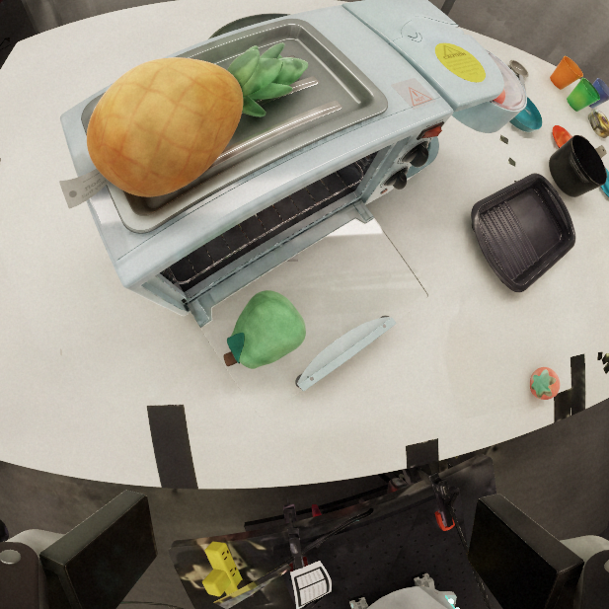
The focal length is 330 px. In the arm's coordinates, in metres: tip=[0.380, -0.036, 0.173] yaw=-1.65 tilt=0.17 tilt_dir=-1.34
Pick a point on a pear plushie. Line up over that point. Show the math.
Pear plushie: pixel (263, 317)
Spot straight below the gripper: (277, 398)
Offset right in the image ≈ -0.015 m
Offset up in the image ≈ 0.081 m
Image right, in the arm's axes = (cos(yaw), sin(yaw)) = (cos(-1.65), sin(-1.65)) = (-0.079, -0.997)
Image up, in the arm's axes = (-sin(yaw), cos(yaw)) = (0.997, -0.079)
Move = offset right * image right + offset up * image up = -0.015 * (-0.079, -0.997) + 0.081 * (0.997, -0.079) = (0.082, 0.009) m
Goal = tip + move = (0.380, -0.036) + (0.082, 0.009) = (0.462, -0.027) m
Distance to move = sqrt(0.082^2 + 0.009^2) = 0.082 m
Already lined up (within 0.02 m)? 0.082 >= 0.02, so no
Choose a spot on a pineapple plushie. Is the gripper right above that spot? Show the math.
Pineapple plushie: pixel (163, 145)
Spot straight below the gripper: (277, 398)
Offset right in the image ≈ -0.072 m
Offset up in the image ≈ 0.152 m
Image right, in the arm's axes = (cos(yaw), sin(yaw)) = (cos(-1.65), sin(-1.65)) = (-0.079, -0.997)
Image up, in the arm's axes = (-sin(yaw), cos(yaw)) = (0.997, -0.079)
Move = offset right * image right + offset up * image up = -0.072 * (-0.079, -0.997) + 0.152 * (0.997, -0.079) = (0.157, 0.060) m
Goal = tip + move = (0.380, -0.036) + (0.157, 0.060) = (0.537, 0.024) m
Distance to move = sqrt(0.157^2 + 0.060^2) = 0.168 m
Lined up (within 0.02 m)? 0.168 >= 0.02, so no
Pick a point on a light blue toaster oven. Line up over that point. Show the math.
Light blue toaster oven: pixel (355, 277)
Spot straight below the gripper: (277, 398)
Offset right in the image ≈ 0.089 m
Offset up in the image ≈ 0.135 m
Image right, in the arm's axes = (cos(yaw), sin(yaw)) = (cos(-1.65), sin(-1.65)) = (-0.079, -0.997)
Image up, in the arm's axes = (-sin(yaw), cos(yaw)) = (0.997, -0.079)
Move = offset right * image right + offset up * image up = 0.089 * (-0.079, -0.997) + 0.135 * (0.997, -0.079) = (0.128, -0.099) m
Goal = tip + move = (0.380, -0.036) + (0.128, -0.099) = (0.508, -0.135) m
Distance to move = sqrt(0.128^2 + (-0.099)^2) = 0.162 m
Already lined up (within 0.02 m)? 0.162 >= 0.02, so no
